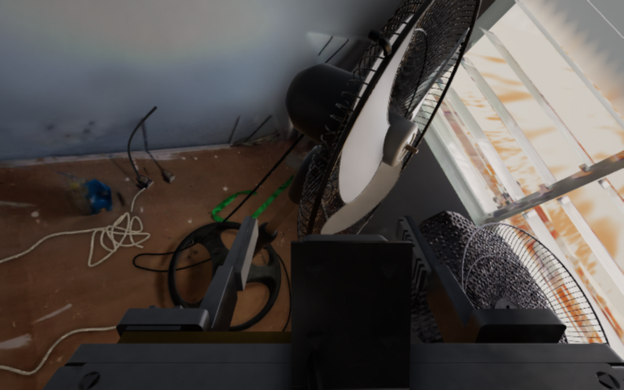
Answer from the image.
I'd like to know the distance between the surface at (147,268) and the surface at (273,281). Give it in centimeters. Leave out the unit. -> 45.7
The surface at (310,225) and the surface at (466,318): which of them is farther from the lens? -> surface at (310,225)
Find the depth of the surface at (478,369). Give it in centimeters. Leave out the unit. -> 7.8
Is the surface at (60,339) more than 200 centimeters from where the picture was taken? (yes/no) -> No.
